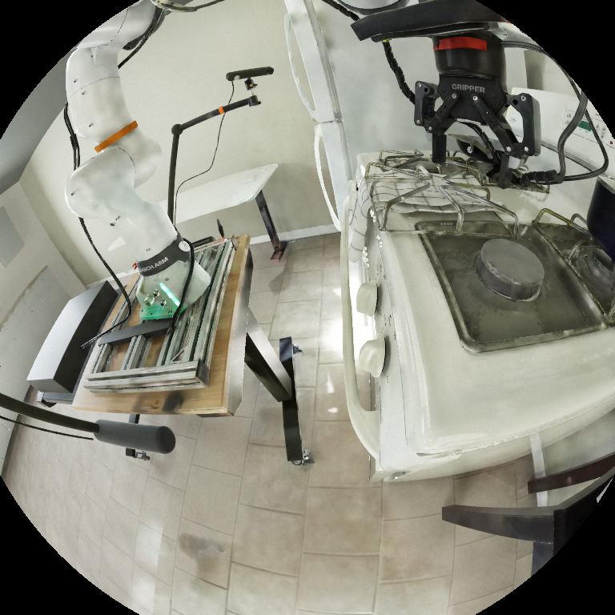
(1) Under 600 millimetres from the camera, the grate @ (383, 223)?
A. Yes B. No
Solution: A
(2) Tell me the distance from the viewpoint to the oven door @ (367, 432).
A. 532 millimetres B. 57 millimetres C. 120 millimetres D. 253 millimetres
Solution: D
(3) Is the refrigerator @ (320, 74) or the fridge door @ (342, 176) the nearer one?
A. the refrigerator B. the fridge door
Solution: A
